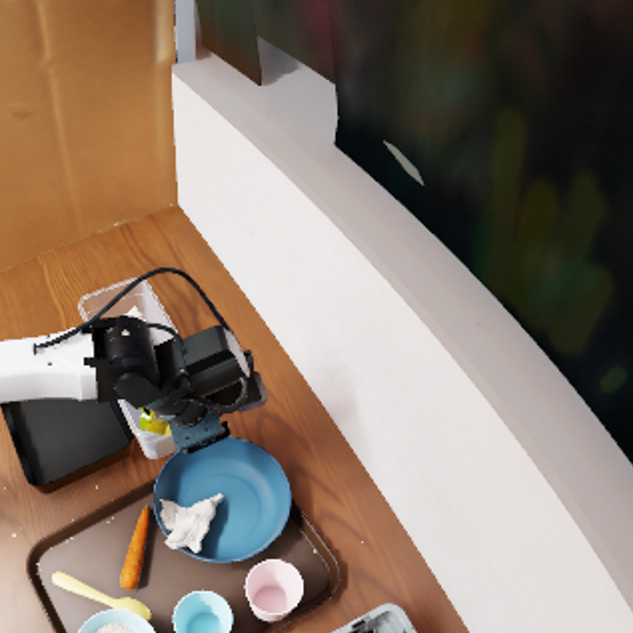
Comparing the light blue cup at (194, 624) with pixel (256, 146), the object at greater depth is pixel (256, 146).
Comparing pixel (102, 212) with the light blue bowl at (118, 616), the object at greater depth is pixel (102, 212).
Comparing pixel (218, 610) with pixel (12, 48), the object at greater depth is pixel (12, 48).
